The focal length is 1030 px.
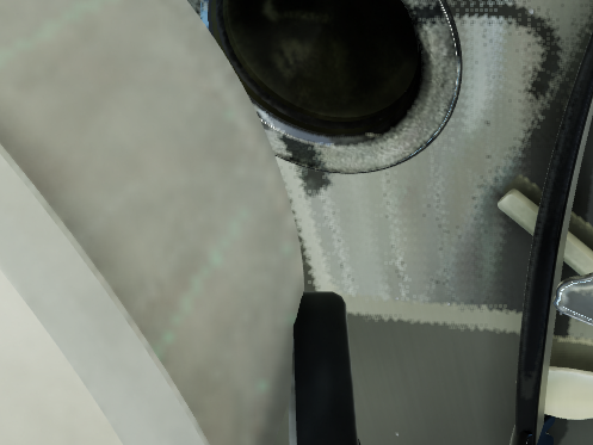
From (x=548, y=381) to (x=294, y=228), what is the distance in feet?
1.13

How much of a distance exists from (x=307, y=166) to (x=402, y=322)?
88 millimetres

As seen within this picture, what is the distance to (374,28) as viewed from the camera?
39.4 cm

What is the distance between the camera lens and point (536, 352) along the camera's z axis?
1.301ft

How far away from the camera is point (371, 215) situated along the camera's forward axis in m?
0.43

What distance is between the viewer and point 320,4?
0.40 meters

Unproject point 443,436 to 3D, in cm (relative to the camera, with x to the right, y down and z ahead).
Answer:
(7.1, 10.3, 49.9)

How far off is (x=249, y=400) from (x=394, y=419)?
41.1cm

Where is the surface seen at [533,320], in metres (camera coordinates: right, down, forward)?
(0.088, 0.037, 0.387)

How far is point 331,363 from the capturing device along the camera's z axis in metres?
0.12

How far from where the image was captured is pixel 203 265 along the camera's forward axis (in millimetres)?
98

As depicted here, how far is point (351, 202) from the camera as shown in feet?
1.41

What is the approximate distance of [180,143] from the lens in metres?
0.10

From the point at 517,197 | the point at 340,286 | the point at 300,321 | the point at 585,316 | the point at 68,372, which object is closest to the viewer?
the point at 300,321

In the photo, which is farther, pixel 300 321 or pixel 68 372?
pixel 68 372

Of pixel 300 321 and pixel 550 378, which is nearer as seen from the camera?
pixel 300 321

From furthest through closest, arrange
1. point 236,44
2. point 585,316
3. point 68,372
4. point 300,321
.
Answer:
point 236,44
point 585,316
point 68,372
point 300,321

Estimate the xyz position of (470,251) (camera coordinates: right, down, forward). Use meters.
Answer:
(0.070, 0.012, 0.418)

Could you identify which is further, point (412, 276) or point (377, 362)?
point (377, 362)

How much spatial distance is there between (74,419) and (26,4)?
106 millimetres

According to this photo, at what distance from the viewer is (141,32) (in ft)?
0.33

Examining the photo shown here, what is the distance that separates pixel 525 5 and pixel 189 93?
0.845 feet
